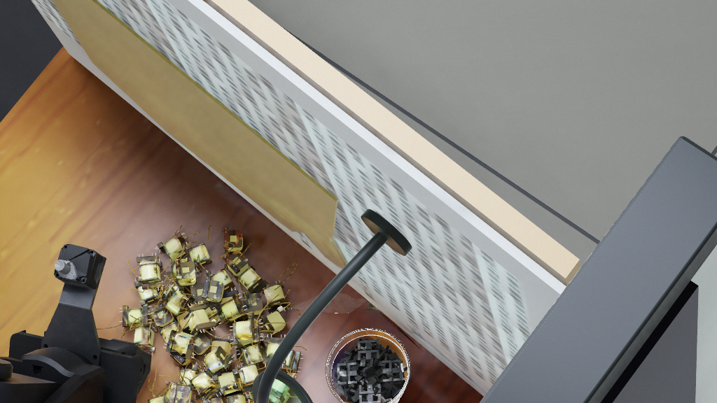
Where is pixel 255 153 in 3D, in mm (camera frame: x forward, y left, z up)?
(1373, 68, 32)

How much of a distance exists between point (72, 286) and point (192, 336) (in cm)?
13.3

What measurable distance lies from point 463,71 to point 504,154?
11.5cm

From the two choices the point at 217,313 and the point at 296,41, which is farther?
the point at 217,313

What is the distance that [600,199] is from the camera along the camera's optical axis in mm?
2366

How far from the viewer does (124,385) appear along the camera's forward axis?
4.831 feet

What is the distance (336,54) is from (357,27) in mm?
41

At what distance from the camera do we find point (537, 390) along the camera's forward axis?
89.0 centimetres

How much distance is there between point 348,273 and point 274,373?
0.264 feet

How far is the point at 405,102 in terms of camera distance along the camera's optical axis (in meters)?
2.436

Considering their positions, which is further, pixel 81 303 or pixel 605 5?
pixel 605 5

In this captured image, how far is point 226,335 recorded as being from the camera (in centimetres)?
157.2

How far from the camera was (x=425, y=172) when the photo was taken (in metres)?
1.065

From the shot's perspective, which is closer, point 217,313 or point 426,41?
point 217,313

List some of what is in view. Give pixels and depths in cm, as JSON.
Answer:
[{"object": "round magnifying glass", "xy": [266, 390], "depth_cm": 128.1}, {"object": "heaped yellow coil", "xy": [246, 376], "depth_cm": 155.9}, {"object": "brown sheet", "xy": [283, 187], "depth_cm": 140.8}]

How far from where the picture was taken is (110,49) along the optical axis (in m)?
1.468

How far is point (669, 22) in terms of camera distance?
242.0cm

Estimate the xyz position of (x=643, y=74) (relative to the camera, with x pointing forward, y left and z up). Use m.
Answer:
(2.405, -0.331, 0.147)
